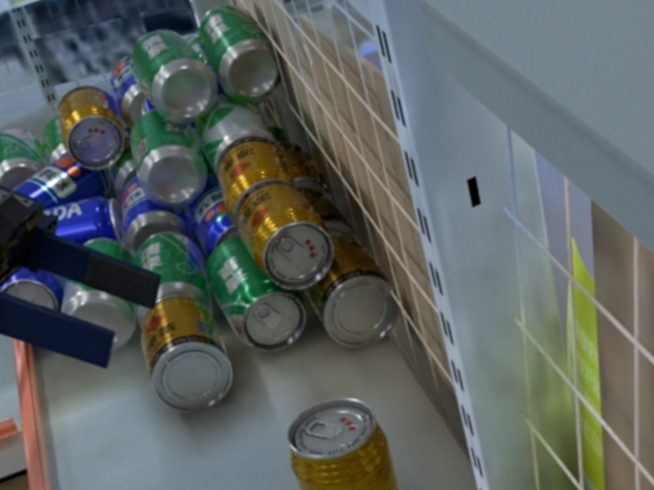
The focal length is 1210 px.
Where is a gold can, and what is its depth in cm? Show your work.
Location: (203, 363)
Opposite edges: (146, 362), (223, 343)
Span in the image = sqrt((223 - 146)**2 + (362 - 343)**2) = 79 px
Real span ~ 6.4 cm
Distance = focal length * real span / span in the image = 1210 * 6.4 / 79 = 98.0 cm
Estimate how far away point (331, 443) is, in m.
0.777
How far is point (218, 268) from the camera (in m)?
1.056
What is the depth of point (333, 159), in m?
1.094
